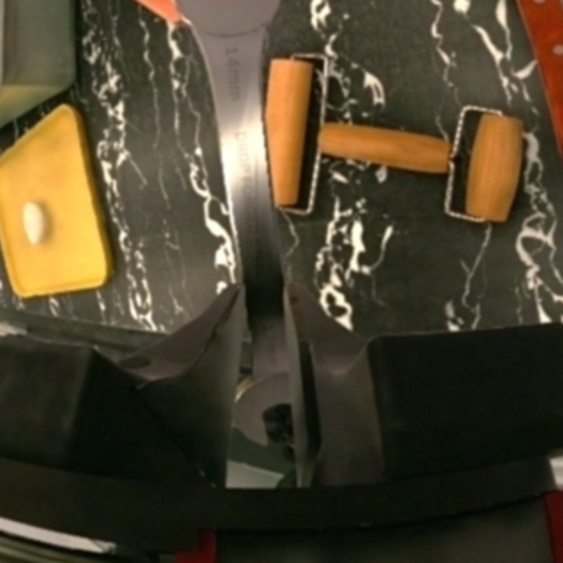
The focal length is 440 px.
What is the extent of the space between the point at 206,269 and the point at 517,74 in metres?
0.308

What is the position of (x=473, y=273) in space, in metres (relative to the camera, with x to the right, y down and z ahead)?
(0.132, -0.003, 0.285)

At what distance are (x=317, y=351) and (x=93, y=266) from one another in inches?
19.03

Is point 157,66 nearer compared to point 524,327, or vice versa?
point 524,327

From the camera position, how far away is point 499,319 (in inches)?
11.16

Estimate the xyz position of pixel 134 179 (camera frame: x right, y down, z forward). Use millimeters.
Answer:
(-154, -103, 433)

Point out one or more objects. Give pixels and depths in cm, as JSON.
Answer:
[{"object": "yellow tray", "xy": [71, 243], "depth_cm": 52.2}, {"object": "wooden dough roller", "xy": [282, 100], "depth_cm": 29.0}, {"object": "silver wrench", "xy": [231, 35], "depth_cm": 11.8}]

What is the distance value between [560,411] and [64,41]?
551 mm

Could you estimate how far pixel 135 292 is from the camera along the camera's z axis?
0.479 meters

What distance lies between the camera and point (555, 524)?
0.027 metres

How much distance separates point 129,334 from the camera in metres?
0.523

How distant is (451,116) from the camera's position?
0.858ft

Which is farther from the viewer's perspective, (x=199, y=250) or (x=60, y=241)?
(x=60, y=241)

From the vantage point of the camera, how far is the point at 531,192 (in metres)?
0.249

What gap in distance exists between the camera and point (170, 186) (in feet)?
1.338

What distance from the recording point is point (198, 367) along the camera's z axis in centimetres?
7.9

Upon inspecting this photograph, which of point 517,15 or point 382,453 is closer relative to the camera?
point 382,453

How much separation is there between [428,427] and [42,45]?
0.527 m
